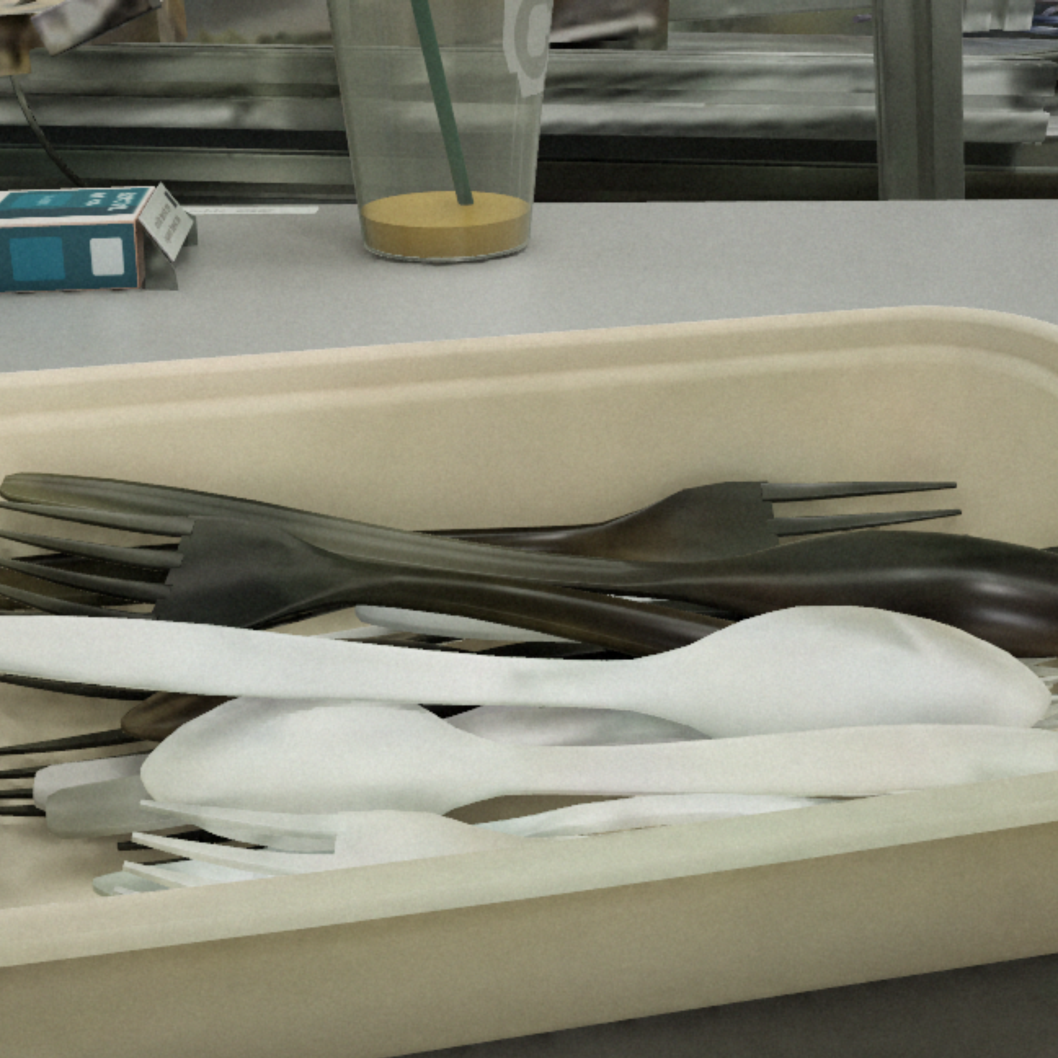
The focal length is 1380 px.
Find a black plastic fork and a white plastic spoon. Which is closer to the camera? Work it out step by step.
Black plastic fork: pixel (240, 586), depth: about 21.7 cm
White plastic spoon: pixel (857, 673), depth: about 19.4 cm
Comparison: 19.4 < 21.7
Closer: white plastic spoon
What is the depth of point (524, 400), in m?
0.25
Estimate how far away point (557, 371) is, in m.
0.26
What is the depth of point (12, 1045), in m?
0.14
